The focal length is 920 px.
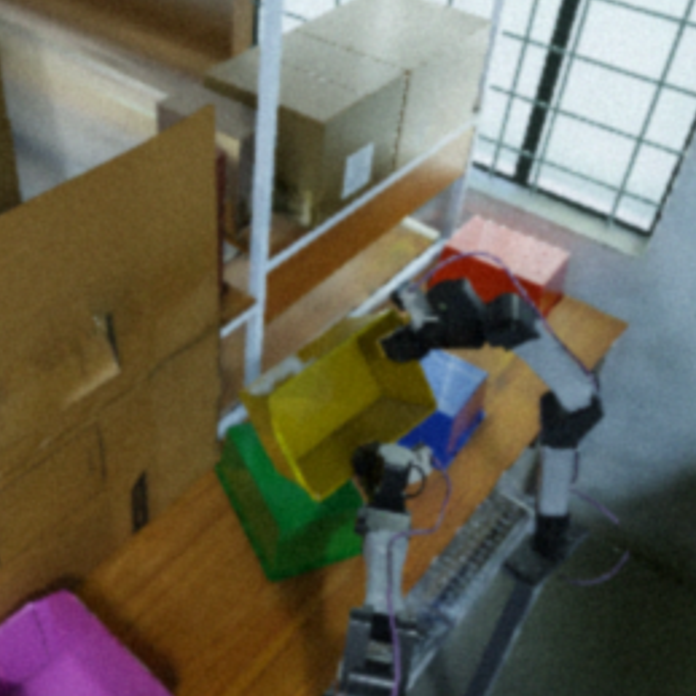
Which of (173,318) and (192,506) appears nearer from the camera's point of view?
(173,318)

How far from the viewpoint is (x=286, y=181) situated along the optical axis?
1889mm

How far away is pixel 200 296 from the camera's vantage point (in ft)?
5.40

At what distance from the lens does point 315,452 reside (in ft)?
5.74

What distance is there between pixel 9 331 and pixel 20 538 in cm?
43.1

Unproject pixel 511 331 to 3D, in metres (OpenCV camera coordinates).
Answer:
(0.254, -0.028, 1.523)

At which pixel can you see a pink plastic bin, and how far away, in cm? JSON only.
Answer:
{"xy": [44, 662], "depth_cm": 160.9}

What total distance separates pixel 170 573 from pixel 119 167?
2.807 ft

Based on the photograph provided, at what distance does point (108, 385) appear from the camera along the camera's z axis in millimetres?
1519

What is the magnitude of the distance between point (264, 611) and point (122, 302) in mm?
685

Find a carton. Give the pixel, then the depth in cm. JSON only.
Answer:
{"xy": [439, 108], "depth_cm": 216.9}

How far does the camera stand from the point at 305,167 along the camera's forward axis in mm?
1840

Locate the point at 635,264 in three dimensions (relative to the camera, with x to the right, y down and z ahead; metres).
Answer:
(0.741, -0.224, 2.544)

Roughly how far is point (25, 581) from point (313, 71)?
45.84 inches

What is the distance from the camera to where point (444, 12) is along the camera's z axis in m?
2.20

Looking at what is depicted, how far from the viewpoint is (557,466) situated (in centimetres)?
175.3

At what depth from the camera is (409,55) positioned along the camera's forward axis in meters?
2.01
